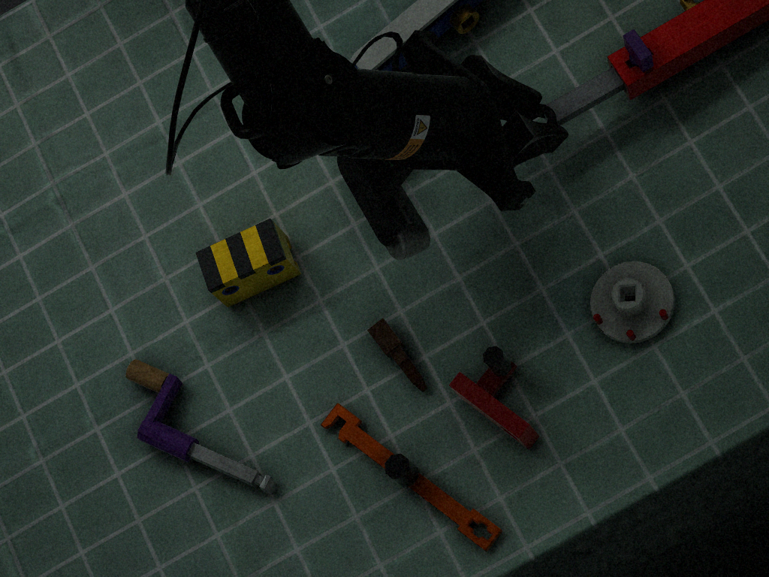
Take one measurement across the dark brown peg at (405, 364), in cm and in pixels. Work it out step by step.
Real size ≈ 5.9 cm
Opposite edges: (375, 323), (425, 390)
Size in pixels = √((425 - 375)² + (390 - 323)²) = 84 px
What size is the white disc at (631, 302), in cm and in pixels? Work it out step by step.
Real size ≈ 5.8 cm
Opposite edges: (590, 302), (674, 302)
Size in pixels = 674 - 590 = 84 px
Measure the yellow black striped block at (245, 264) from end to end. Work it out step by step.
Real size ≈ 6.9 cm
Opposite edges: (205, 282), (290, 244)
Size in pixels = √((290 - 205)² + (282 - 244)²) = 93 px
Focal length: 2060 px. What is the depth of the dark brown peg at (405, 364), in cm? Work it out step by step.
Distance = focal length × real size / size in pixels = 2060 × 5.9 / 84 = 144.7 cm
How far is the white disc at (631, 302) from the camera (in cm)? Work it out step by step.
Distance = focal length × real size / size in pixels = 2060 × 5.8 / 84 = 142.2 cm
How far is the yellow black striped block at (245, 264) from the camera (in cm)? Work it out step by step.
Distance = focal length × real size / size in pixels = 2060 × 6.9 / 93 = 152.8 cm
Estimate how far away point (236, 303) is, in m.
1.50
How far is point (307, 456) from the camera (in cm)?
144.6
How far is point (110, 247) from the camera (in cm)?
154.3
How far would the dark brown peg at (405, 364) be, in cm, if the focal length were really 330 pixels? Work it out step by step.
Distance = focal length × real size / size in pixels = 330 × 5.9 / 84 = 23.2 cm
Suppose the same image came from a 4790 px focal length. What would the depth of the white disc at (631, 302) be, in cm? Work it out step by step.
Distance = focal length × real size / size in pixels = 4790 × 5.8 / 84 = 330.7 cm
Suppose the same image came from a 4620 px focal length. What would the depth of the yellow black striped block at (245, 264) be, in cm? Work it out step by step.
Distance = focal length × real size / size in pixels = 4620 × 6.9 / 93 = 342.8 cm
